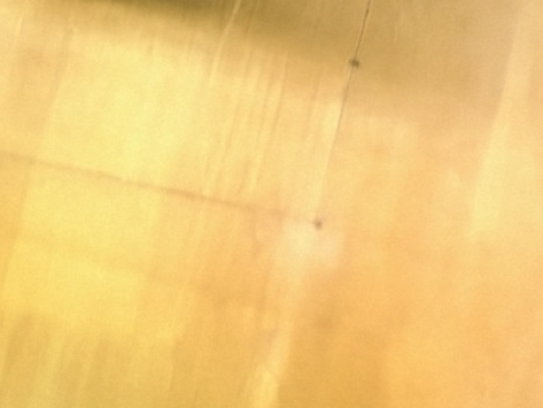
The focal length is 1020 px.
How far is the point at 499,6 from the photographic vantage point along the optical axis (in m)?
0.549

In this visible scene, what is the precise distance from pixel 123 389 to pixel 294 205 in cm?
13.0

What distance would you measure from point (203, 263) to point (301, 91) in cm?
10.5

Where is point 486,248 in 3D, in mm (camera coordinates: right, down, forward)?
(111, 23, 539)

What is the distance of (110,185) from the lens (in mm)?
538

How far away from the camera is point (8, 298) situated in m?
0.532

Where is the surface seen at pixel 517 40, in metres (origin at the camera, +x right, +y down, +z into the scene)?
(0.130, -0.087, 0.548)

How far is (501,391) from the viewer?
0.533 m

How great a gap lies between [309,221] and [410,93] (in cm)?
8.6

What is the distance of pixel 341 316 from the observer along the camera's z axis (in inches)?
21.05

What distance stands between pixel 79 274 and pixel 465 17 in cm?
24.6

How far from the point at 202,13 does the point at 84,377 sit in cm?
20.3

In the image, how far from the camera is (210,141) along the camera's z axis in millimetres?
541

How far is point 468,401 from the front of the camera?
1.746 ft

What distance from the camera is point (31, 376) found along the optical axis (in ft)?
1.736

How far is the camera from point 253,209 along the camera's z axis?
0.538 m

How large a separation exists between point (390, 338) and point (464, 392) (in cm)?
4.5

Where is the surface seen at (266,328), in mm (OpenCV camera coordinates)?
(-3, 64, 533)
